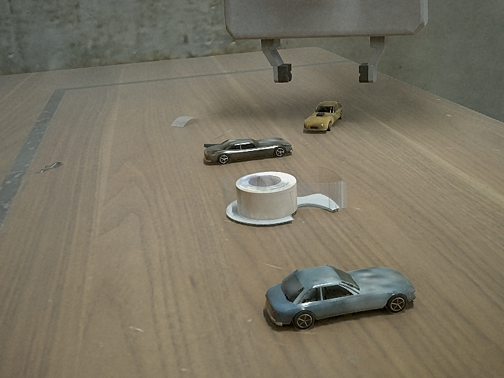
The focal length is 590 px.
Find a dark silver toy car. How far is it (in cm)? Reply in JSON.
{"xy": [260, 149], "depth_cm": 52.3}
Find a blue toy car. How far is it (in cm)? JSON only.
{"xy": [375, 292], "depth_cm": 28.1}
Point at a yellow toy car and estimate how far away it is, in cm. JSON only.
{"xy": [321, 117], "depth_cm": 60.0}
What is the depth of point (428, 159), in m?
0.497
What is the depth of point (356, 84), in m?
0.813
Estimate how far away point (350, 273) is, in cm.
29.8
